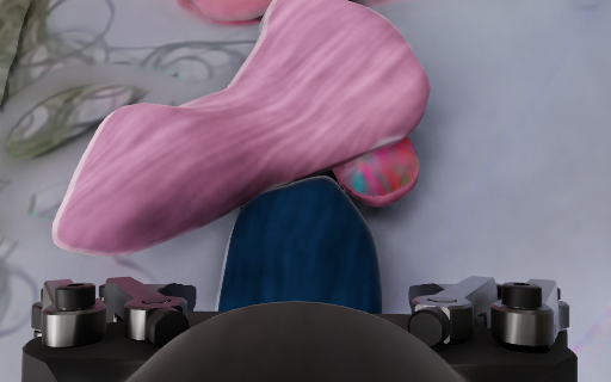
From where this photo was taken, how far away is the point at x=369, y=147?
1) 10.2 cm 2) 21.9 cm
2
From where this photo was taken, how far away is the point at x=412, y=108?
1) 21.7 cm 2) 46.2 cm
1
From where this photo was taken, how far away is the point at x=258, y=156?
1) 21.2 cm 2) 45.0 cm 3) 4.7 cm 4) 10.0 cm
1
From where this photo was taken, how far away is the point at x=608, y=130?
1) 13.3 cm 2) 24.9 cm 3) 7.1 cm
2
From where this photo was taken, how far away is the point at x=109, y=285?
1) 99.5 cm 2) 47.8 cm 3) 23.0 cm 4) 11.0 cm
4
